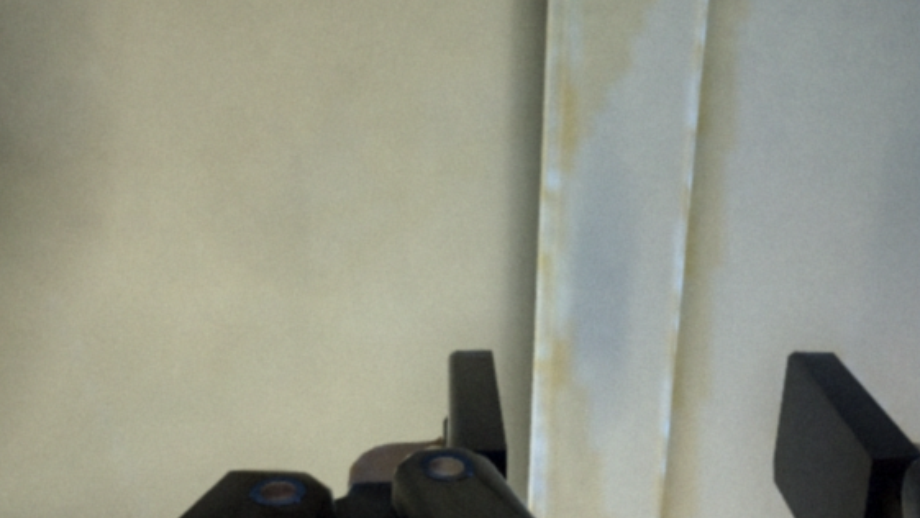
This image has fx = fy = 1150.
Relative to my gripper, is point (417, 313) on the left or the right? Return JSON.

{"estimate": "left"}

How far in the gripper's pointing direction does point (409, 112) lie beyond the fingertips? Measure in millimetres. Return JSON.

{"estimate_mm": 46}

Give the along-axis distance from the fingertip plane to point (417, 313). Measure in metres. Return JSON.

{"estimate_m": 0.047}

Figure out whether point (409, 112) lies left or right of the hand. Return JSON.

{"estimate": "left"}

